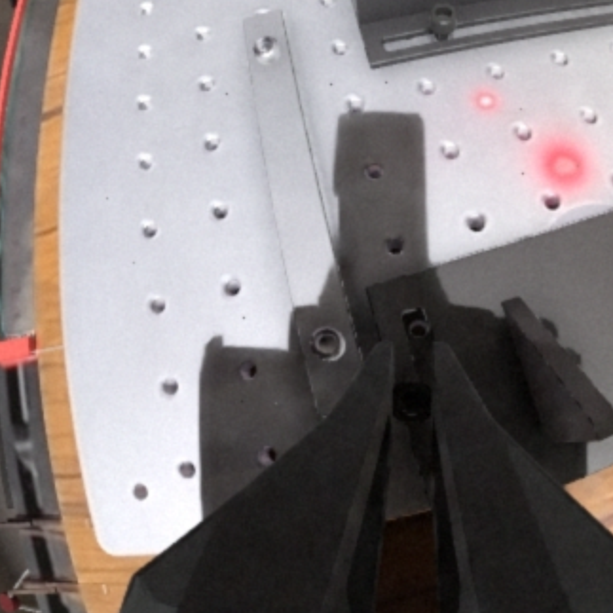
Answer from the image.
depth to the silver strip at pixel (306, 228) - 154 mm
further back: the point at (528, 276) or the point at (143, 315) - the point at (143, 315)
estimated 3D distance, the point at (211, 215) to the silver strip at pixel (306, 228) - 33 mm
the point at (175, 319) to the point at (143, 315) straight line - 11 mm
